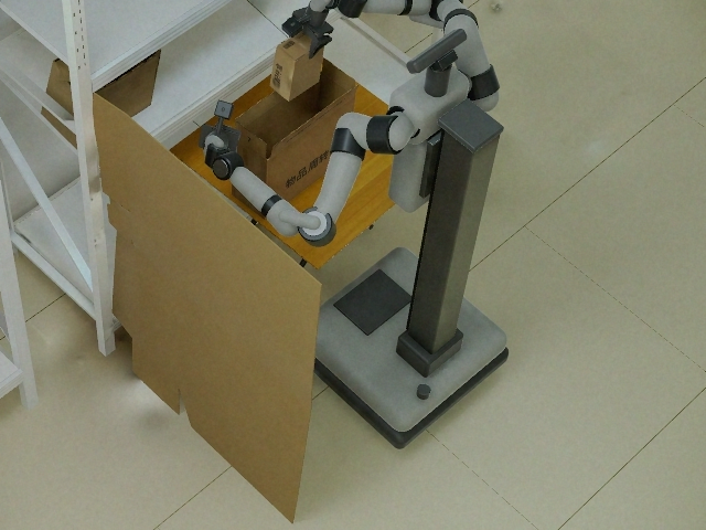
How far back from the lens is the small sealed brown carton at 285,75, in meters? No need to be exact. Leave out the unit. 4.3
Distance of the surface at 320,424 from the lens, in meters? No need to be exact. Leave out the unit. 4.8
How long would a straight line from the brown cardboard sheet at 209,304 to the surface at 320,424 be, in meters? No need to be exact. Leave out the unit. 0.8
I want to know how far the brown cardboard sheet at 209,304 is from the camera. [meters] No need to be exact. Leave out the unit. 4.2
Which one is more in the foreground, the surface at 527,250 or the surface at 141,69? surface at 141,69
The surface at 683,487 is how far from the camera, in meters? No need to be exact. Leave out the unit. 4.8
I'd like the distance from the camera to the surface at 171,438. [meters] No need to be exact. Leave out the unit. 4.8
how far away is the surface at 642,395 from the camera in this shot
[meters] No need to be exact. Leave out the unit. 5.0
